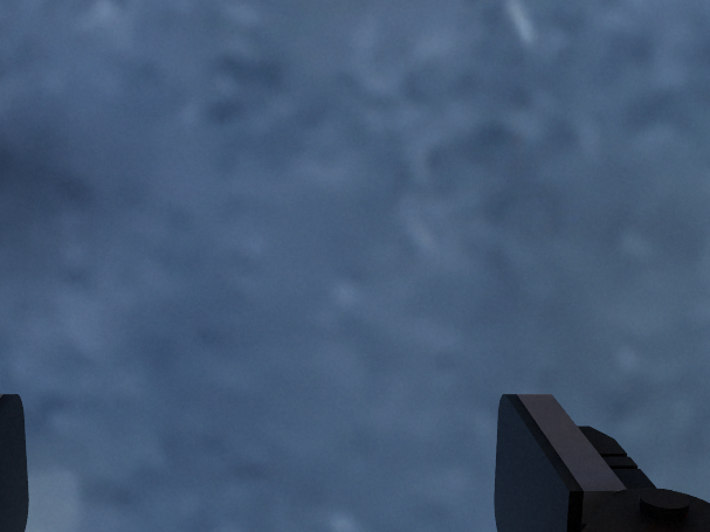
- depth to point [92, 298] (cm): 27.6
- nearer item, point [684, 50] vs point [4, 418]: point [4, 418]
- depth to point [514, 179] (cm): 27.5
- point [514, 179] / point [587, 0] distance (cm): 4.9
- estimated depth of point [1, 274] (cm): 27.3
